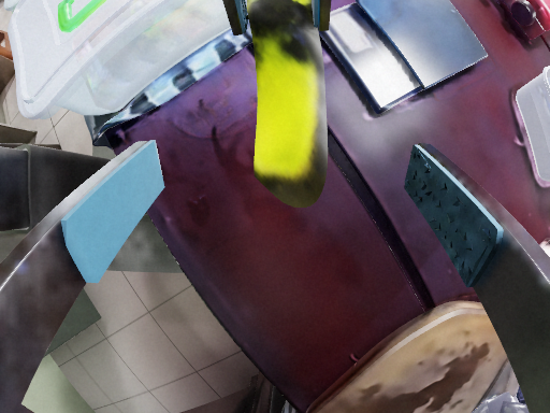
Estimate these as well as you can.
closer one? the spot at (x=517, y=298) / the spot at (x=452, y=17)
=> the spot at (x=517, y=298)
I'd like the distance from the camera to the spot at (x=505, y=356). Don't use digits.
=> nine inches
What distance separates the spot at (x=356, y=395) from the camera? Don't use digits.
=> nine inches
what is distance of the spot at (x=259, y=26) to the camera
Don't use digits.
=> five inches
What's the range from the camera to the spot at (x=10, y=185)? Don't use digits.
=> ten inches
